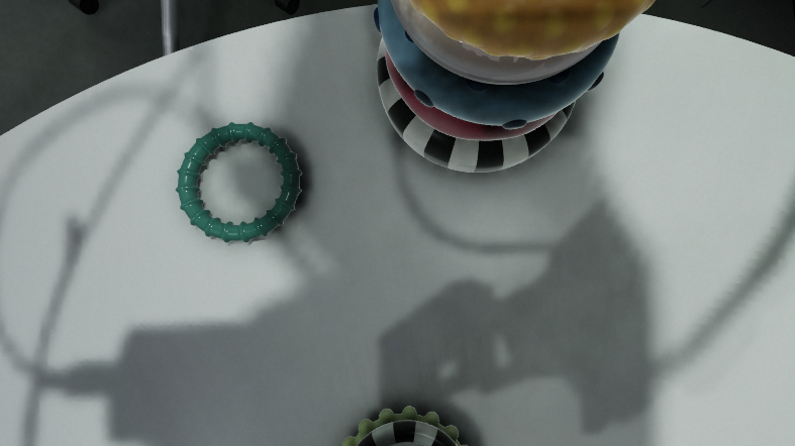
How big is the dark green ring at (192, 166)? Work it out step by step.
True size ≈ 6.0 cm
Opposite edges: (178, 182), (299, 182)
Size in the image = 299 - 178 = 121 px
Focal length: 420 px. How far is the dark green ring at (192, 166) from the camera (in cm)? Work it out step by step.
Depth = focal length · true size / size in the image = 420 · 6.0 / 121 = 20.8 cm
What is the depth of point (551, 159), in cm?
22.3
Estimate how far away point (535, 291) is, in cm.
21.4
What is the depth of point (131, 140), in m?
0.222
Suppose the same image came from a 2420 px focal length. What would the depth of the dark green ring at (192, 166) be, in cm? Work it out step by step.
Depth = focal length · true size / size in the image = 2420 · 6.0 / 121 = 120.0 cm
